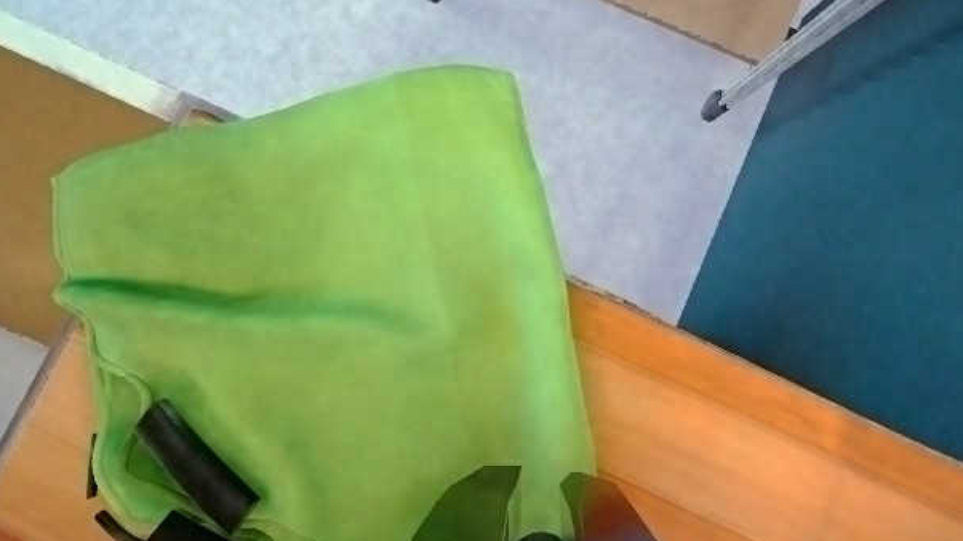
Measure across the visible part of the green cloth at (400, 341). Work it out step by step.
True span ≈ 14.1 cm
Opposite edges: (97, 418), (567, 300)
Apparent span = sqrt((567 - 97)^2 + (418 - 300)^2) = 485 px
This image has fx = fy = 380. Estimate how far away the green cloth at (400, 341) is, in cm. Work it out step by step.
Distance = focal length * true span / apparent span = 380 * 14.1 / 485 = 11.0 cm
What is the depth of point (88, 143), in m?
0.22
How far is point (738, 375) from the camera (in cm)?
11.7
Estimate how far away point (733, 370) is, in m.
0.12
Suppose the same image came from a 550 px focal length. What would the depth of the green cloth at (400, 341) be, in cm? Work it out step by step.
Distance = focal length * true span / apparent span = 550 * 14.1 / 485 = 16.0 cm
